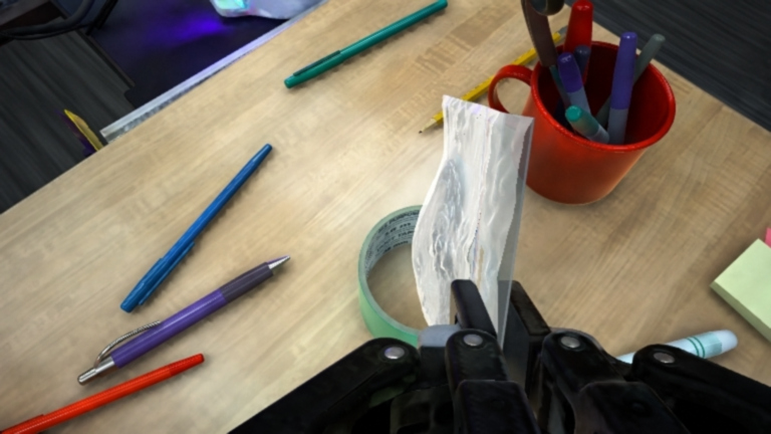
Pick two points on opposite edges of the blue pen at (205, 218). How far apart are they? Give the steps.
True size ~ 15.0 cm
Opposite edges: (125, 311), (270, 144)
Size in the image = sqrt((270 - 125)**2 + (311 - 144)**2) = 221 px
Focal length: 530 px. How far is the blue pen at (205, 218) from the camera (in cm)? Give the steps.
Distance = focal length * true size / size in the image = 530 * 15.0 / 221 = 36.0 cm
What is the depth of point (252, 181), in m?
0.387
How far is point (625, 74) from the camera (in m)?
0.333
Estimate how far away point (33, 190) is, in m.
1.480
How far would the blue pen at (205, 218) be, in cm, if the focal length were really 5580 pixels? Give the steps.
Distance = focal length * true size / size in the image = 5580 * 15.0 / 221 = 378.7 cm
